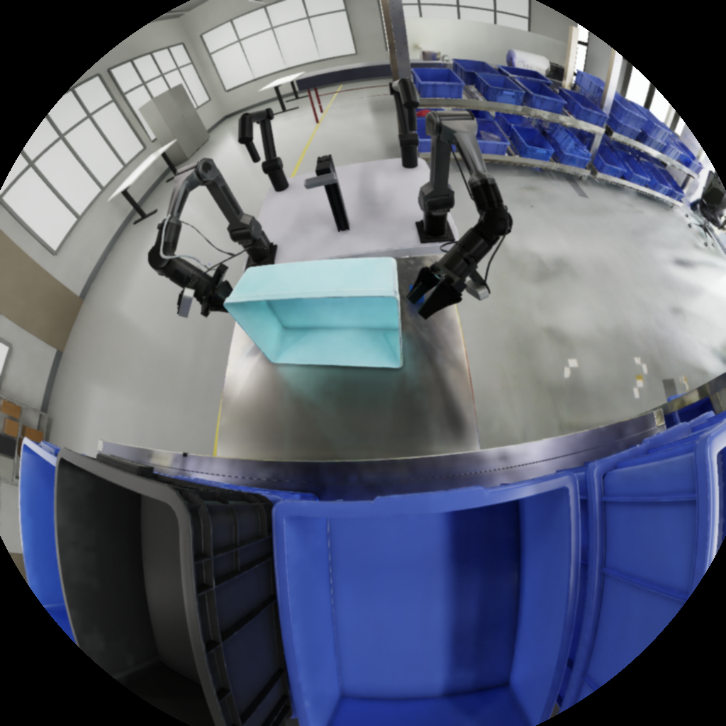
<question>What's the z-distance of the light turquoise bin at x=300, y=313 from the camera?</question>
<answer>64.4 centimeters</answer>
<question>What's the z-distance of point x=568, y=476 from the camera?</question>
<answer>23.8 centimeters</answer>
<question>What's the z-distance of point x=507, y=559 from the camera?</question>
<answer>33.4 centimeters</answer>
